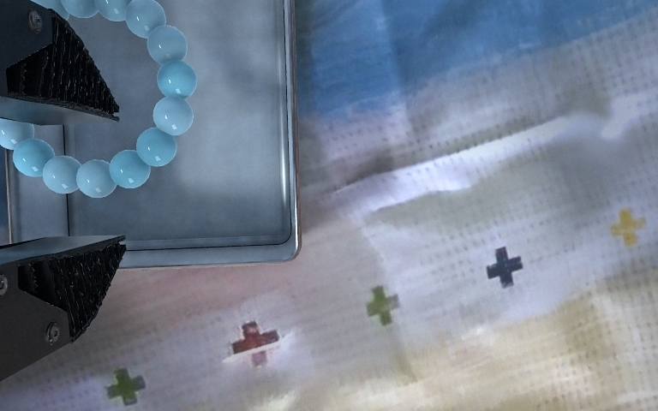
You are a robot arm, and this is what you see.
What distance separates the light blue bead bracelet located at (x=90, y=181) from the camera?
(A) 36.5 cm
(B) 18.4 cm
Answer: (B)
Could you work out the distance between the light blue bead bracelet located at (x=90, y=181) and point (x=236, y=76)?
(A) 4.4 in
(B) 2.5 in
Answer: (A)
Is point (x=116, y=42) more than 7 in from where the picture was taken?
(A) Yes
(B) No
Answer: (A)
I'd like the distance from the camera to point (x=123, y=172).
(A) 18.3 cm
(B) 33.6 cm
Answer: (A)
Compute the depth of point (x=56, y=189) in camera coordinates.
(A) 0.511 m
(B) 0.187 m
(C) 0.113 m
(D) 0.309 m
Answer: (B)
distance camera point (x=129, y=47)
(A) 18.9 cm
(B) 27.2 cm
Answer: (B)
